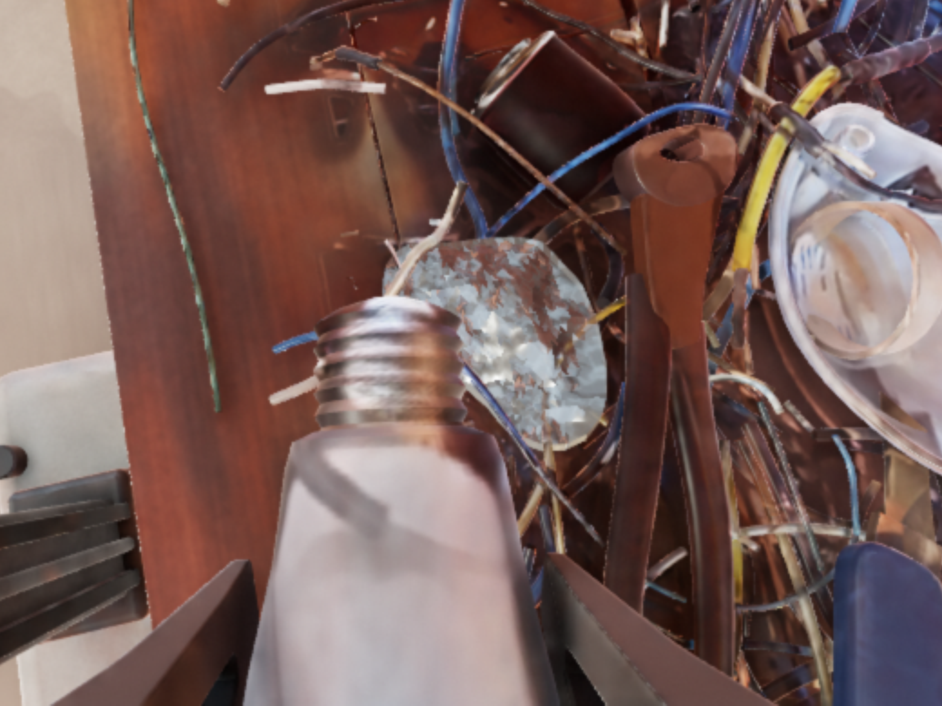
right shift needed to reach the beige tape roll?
Yes
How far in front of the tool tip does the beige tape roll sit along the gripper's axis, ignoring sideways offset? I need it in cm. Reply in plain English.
Something like 9.3 cm.
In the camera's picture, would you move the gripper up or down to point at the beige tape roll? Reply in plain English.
The gripper should go up.
